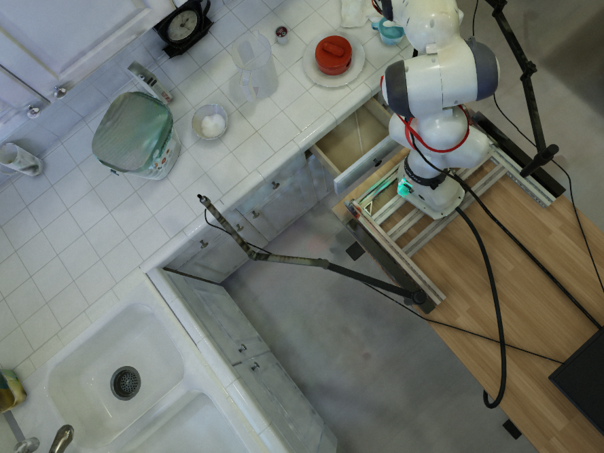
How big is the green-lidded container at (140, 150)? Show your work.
Real size ≈ 27.9 cm
Edges: (101, 119), (177, 157)
Size in the image = √((177 − 101)² + (157 − 119)²) = 85 px
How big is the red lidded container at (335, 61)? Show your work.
Real size ≈ 13.0 cm
Edges: (333, 35), (333, 75)
Size in the image = 75 − 35 = 40 px
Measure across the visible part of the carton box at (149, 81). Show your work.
Real size ≈ 18.5 cm
Edges: (132, 63), (169, 102)
Size in the image = √((169 − 132)² + (102 − 63)²) = 54 px
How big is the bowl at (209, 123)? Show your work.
Real size ≈ 12.1 cm
Edges: (209, 103), (209, 139)
Size in the image = 139 − 103 = 36 px
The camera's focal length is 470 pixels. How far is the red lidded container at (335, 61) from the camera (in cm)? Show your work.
Depth = focal length × real size ÷ size in the image = 470 × 13.0 ÷ 40 = 152.8 cm
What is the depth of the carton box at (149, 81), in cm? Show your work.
Depth = focal length × real size ÷ size in the image = 470 × 18.5 ÷ 54 = 161.0 cm
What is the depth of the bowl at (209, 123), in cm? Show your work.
Depth = focal length × real size ÷ size in the image = 470 × 12.1 ÷ 36 = 158.0 cm
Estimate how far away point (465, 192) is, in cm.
151.8
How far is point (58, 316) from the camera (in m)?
1.524
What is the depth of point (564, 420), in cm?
135.0
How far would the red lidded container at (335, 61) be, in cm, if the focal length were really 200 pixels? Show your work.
Depth = focal length × real size ÷ size in the image = 200 × 13.0 ÷ 40 = 65.0 cm
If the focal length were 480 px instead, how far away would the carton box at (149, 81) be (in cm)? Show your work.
Depth = focal length × real size ÷ size in the image = 480 × 18.5 ÷ 54 = 164.4 cm
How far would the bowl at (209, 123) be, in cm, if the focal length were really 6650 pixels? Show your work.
Depth = focal length × real size ÷ size in the image = 6650 × 12.1 ÷ 36 = 2235.1 cm
